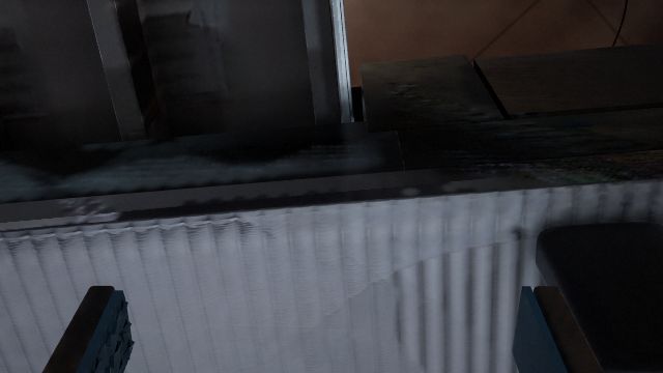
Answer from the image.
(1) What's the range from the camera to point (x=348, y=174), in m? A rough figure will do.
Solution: 0.30
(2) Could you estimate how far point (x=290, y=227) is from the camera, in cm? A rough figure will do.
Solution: 28
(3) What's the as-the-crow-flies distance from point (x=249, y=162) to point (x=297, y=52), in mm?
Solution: 101
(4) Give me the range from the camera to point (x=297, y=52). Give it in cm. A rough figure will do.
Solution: 39
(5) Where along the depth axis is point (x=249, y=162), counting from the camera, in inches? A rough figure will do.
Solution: 13
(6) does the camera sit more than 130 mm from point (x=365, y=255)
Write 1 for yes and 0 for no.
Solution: 1
